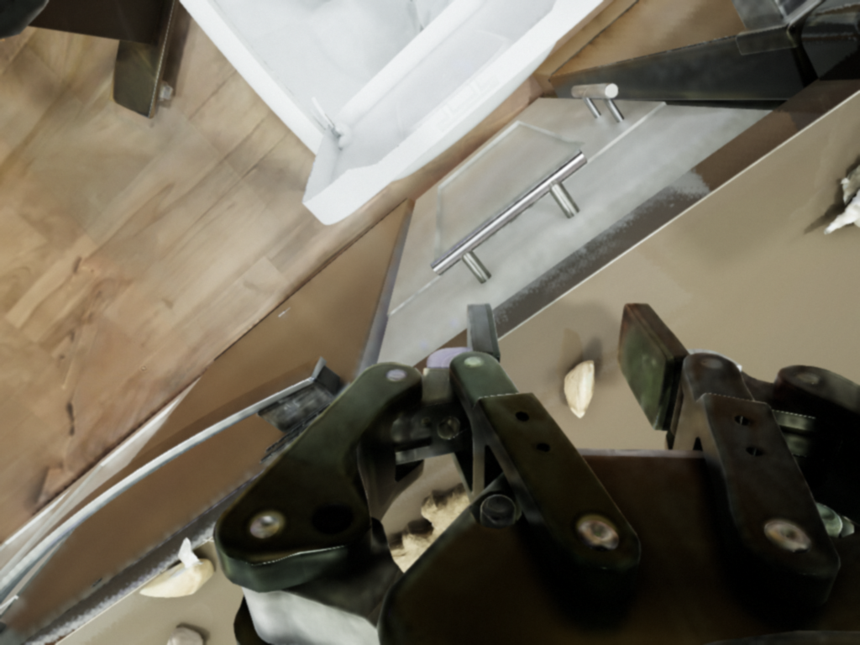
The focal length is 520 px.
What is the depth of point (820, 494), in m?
0.11
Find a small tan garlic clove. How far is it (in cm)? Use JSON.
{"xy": [577, 394], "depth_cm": 25.1}
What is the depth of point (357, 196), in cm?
33.0
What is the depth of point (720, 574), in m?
0.07
